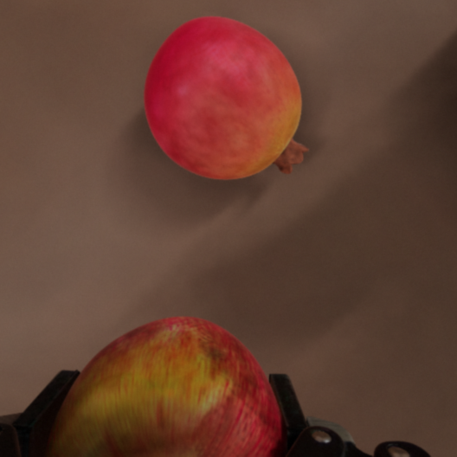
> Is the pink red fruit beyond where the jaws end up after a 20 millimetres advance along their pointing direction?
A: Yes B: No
B
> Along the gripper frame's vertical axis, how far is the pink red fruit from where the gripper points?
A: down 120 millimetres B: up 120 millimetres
B
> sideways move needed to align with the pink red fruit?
Right 13 millimetres
